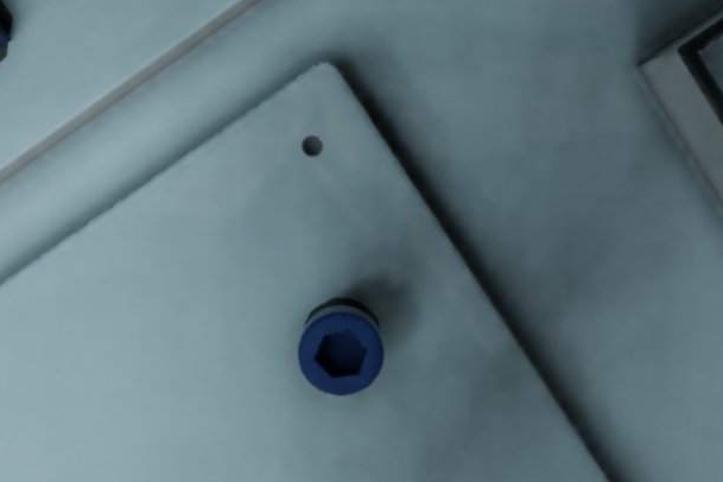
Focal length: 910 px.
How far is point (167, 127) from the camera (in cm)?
15.8
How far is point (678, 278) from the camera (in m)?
0.161
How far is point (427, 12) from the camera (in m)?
0.155
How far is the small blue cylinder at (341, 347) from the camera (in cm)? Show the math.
Real size ~ 1.4 cm
Endpoints: (341, 305), (341, 395)
Size in pixels = 395 - 305 = 90 px
Distance = focal length * real size / size in pixels = 910 * 1.4 / 90 = 14.2 cm
